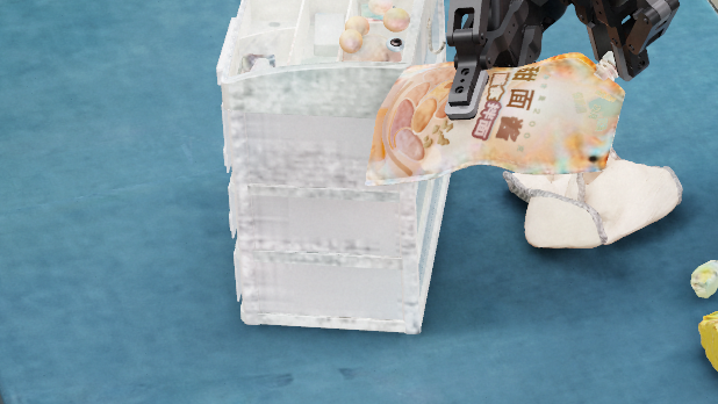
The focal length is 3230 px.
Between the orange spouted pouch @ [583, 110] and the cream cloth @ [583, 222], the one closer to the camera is the orange spouted pouch.
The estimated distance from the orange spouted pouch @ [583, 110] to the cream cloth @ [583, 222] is 1.2 ft.
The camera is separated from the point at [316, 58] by 7.9 ft.
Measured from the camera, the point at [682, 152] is 8.7 ft away.
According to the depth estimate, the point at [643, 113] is 8.8 ft from the camera.
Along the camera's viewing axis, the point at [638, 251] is 8.3 ft out.
